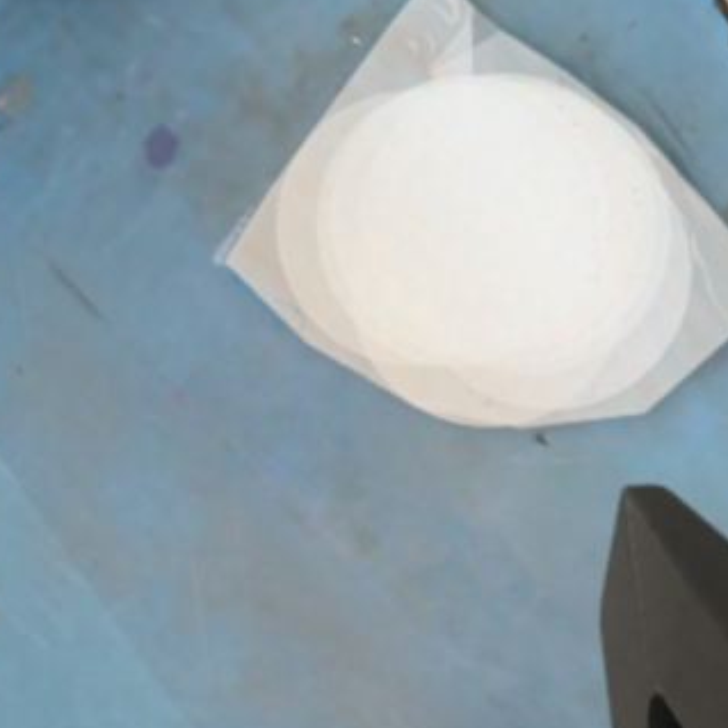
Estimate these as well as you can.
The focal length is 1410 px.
1. distance from camera to pixel (44, 685), in millimeters?
403 mm.
2. How far does the white disc near (425, 245) lie from the point of view of this shot, in millimeters?
340 mm.
3. Estimate the camera's range to pixel (544, 480). Measure in millimeters.
357 mm.
4. How far does the white disc near (425, 245) sit from pixel (44, 685), in millimeters?
173 mm.
5. Roughly how far is pixel (252, 532) from pixel (55, 681) in the actual scene, in millimeters?
77 mm.
6. How far is pixel (576, 557) to pixel (160, 293), in millimeters?
128 mm.
